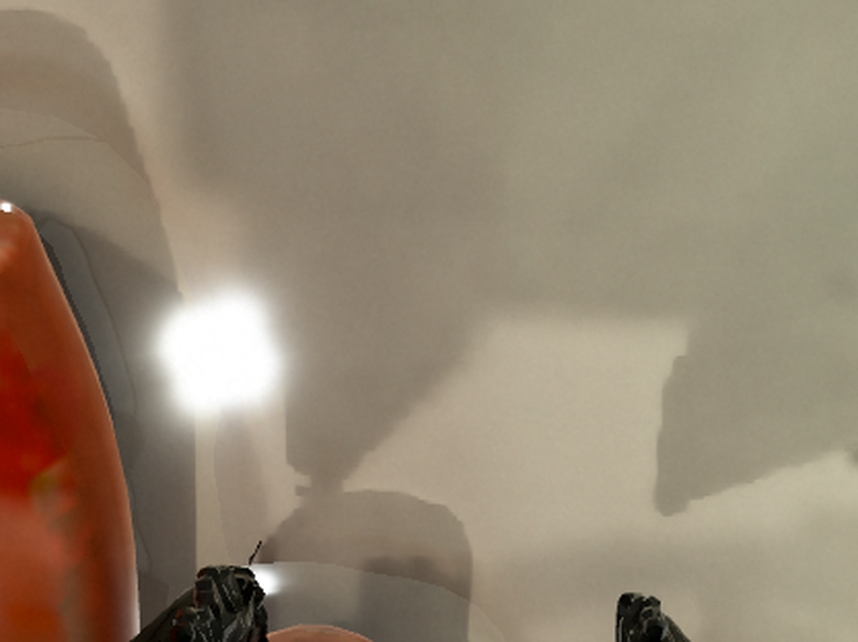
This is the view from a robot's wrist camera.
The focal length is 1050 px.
claw tip to the point at (31, 233) distance = 5.2 cm
axial distance tip to the point at (108, 424) = 0.5 cm
fingertip-to-point at (130, 519) distance = 3.1 cm
the point at (108, 424) L/R of the fingertips = left
